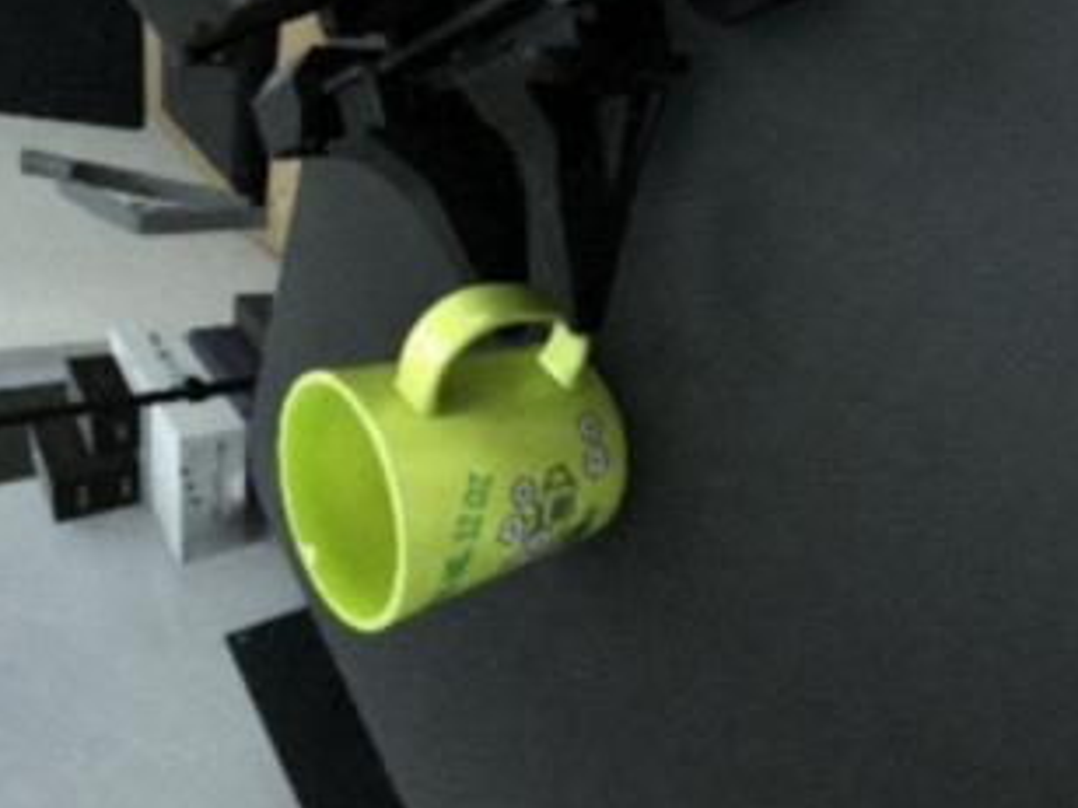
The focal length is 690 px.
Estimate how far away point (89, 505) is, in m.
1.359
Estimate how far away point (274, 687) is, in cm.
115.8
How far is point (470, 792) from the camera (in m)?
0.390
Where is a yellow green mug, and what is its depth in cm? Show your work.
Position in the image: (386, 526)
Opposite edges: (291, 518), (601, 379)
Size in the image = √((601 − 291)² + (518 − 379)²) = 340 px
Actual size ≈ 12.4 cm
Distance from the camera = focal length × actual size / size in the image = 690 × 12.4 / 340 = 25.2 cm
